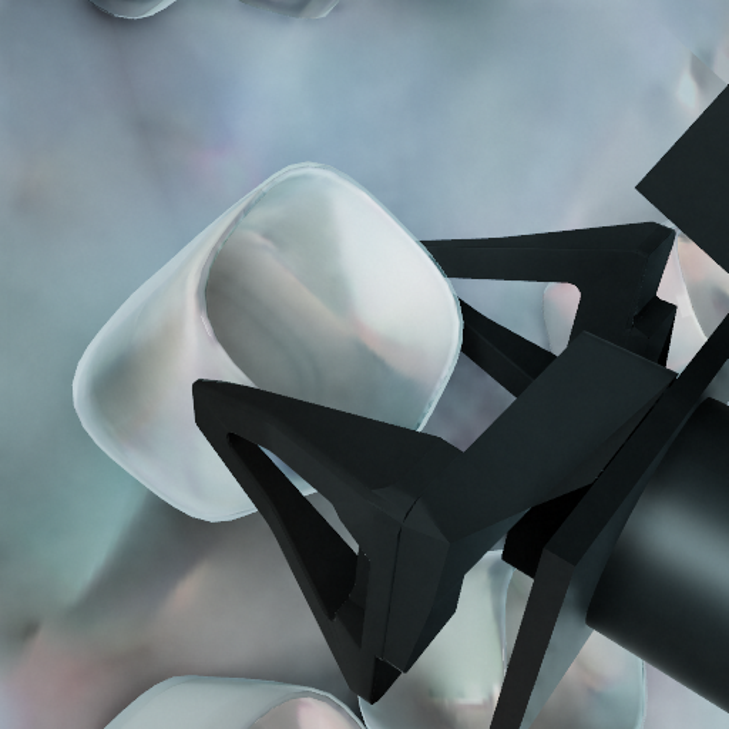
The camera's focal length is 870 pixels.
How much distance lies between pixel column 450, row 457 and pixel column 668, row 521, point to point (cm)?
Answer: 4.4 cm.
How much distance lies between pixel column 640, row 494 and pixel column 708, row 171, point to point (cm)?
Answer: 6.6 cm.
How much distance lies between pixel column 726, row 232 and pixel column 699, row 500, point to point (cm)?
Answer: 5.8 cm.
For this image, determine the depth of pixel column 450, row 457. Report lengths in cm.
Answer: 15.6 cm.
